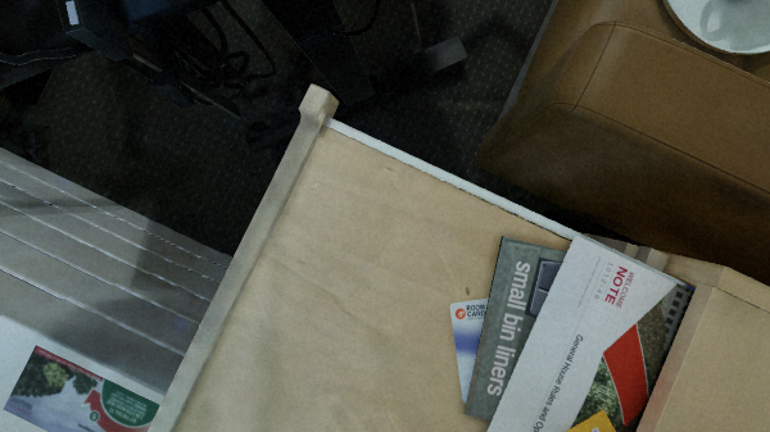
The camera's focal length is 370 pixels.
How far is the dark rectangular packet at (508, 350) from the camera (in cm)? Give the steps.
Physical size ~ 15.4 cm
Edges: (492, 418), (534, 243)
Apparent size = sqrt((534 - 492)**2 + (418 - 243)**2) = 180 px
Distance from the camera = focal length * physical size / apparent size = 370 * 15.4 / 180 = 31.7 cm
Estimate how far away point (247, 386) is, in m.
0.322
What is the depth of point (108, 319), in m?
0.478
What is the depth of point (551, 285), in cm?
32.7
